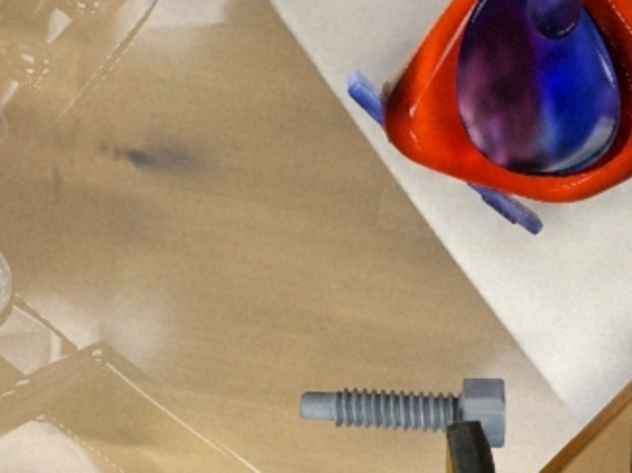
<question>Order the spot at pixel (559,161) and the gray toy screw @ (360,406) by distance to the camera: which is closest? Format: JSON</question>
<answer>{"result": "spot at pixel (559,161)"}</answer>
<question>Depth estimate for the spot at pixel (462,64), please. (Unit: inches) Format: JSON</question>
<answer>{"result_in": 6.5}</answer>
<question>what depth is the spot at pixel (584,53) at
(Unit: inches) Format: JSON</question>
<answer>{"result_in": 6.2}</answer>
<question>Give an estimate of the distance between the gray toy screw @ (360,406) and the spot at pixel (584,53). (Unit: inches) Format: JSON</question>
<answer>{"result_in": 4.0}</answer>
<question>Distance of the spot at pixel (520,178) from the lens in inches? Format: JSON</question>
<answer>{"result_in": 6.7}</answer>
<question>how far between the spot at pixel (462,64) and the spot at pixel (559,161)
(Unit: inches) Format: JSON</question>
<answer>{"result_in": 1.1}</answer>
